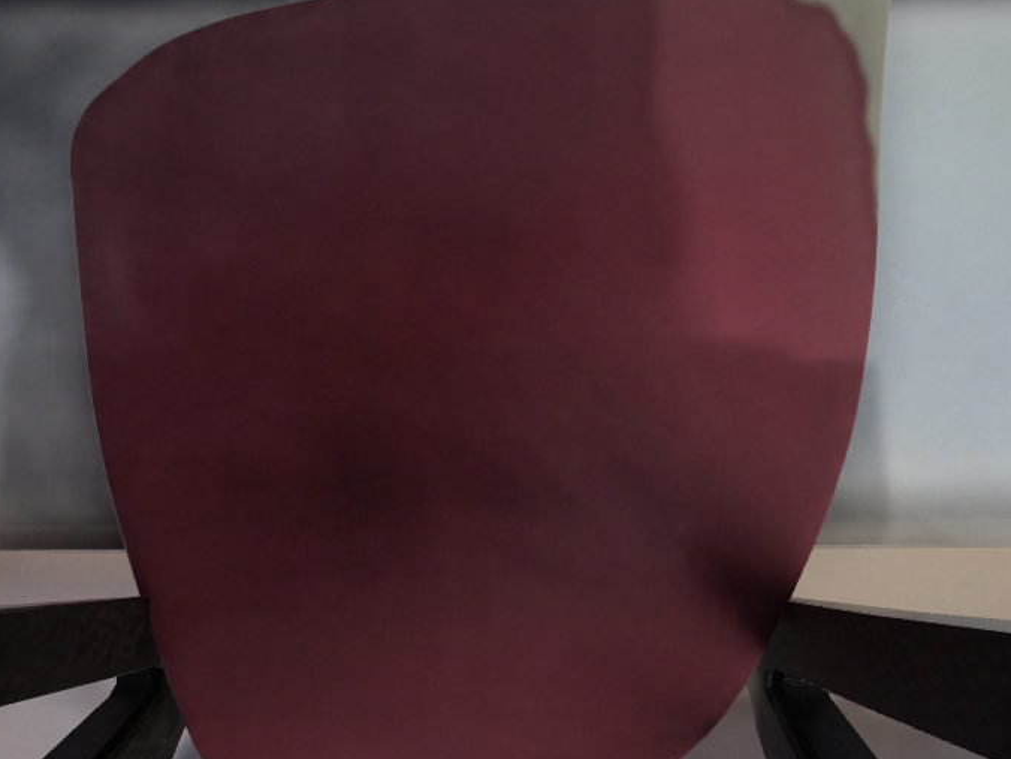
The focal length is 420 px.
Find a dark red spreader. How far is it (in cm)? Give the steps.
Position in the image: (388, 385)
Opposite edges: (91, 402), (858, 402)
Apparent size = 858 - 91 = 767 px
Actual size ~ 10.7 cm
Depth = focal length * actual size / apparent size = 420 * 10.7 / 767 = 5.9 cm
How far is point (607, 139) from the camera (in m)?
0.063
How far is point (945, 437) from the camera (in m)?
0.066
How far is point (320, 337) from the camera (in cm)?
6.2
